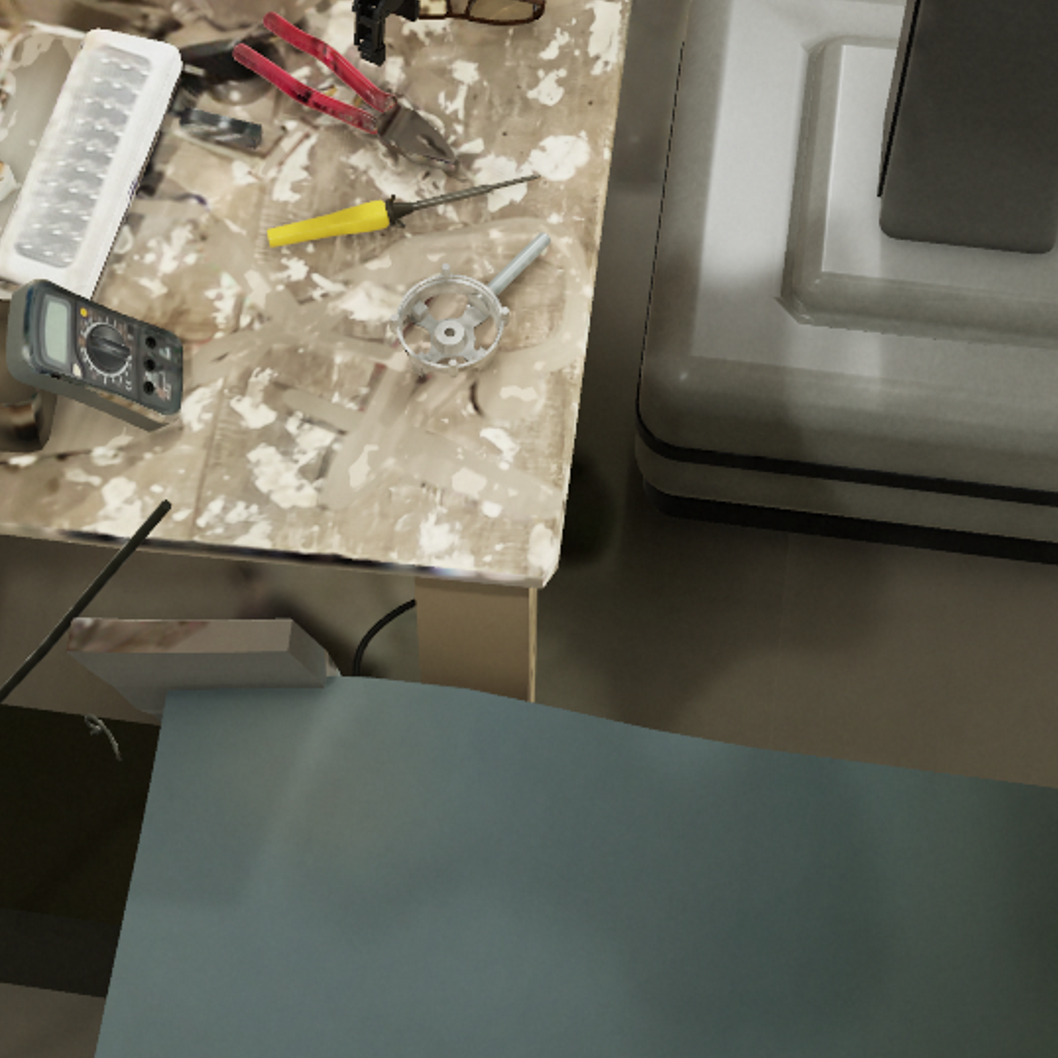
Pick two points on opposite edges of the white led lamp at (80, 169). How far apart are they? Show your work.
True size ≈ 8.6 cm
Opposite edges: (35, 152), (135, 191)
Size in pixels = √((135 − 35)² + (191 − 152)²) = 107 px
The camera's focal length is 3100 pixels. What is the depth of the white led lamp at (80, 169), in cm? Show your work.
Distance = focal length × true size / size in pixels = 3100 × 8.6 / 107 = 249.2 cm
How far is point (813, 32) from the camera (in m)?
3.018
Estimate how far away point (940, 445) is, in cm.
283.3
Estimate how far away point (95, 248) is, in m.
2.412
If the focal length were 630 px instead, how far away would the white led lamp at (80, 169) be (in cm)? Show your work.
Distance = focal length × true size / size in pixels = 630 × 8.6 / 107 = 50.6 cm
